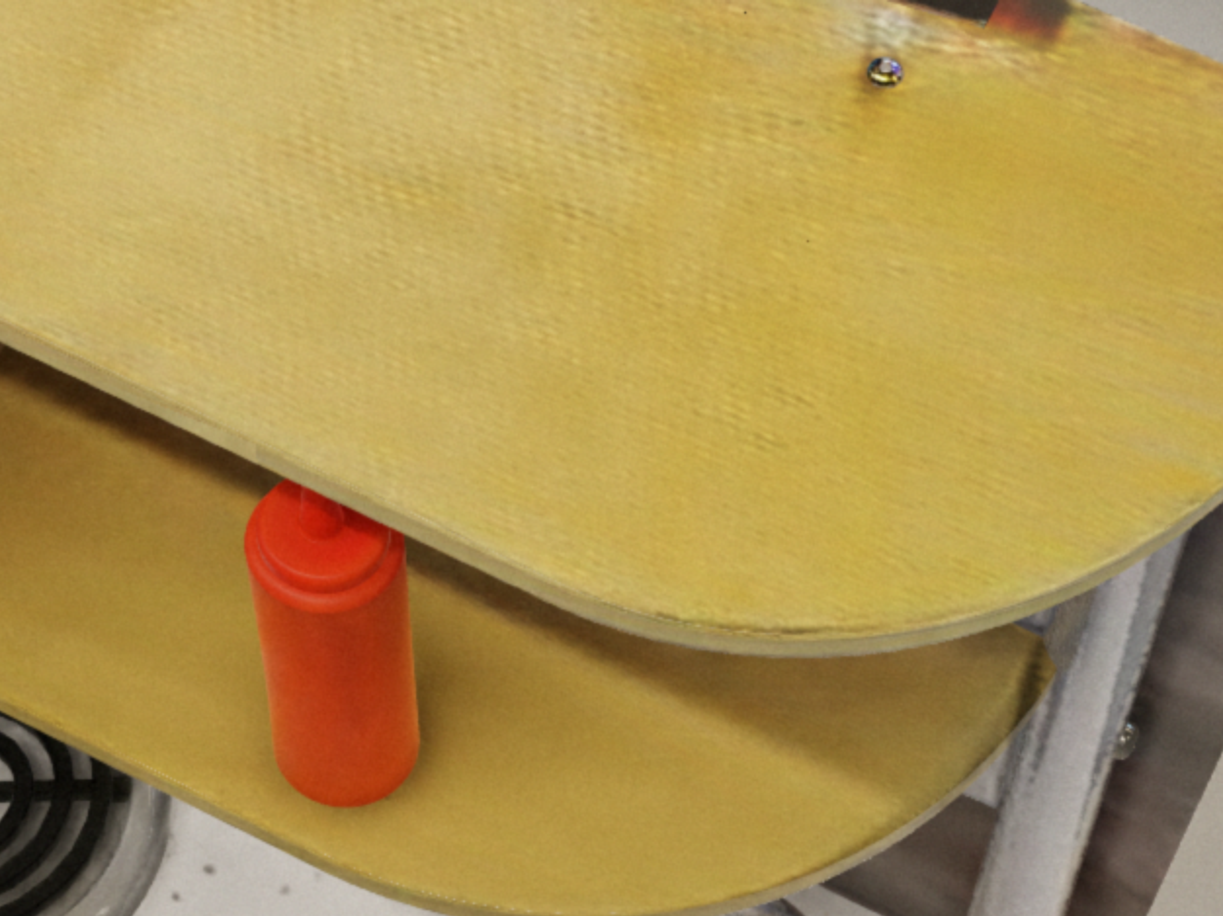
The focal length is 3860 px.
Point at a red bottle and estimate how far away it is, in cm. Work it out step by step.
Position in the image: (323, 643)
Endpoints: (260, 647), (412, 636)
Size in pixels = √((412 - 260)² + (647 - 636)²) = 152 px
Real size ≈ 3.4 cm
Depth = focal length × real size / size in pixels = 3860 × 3.4 / 152 = 86.3 cm
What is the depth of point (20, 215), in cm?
76.2
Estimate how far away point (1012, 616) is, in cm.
73.3
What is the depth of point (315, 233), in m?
0.762
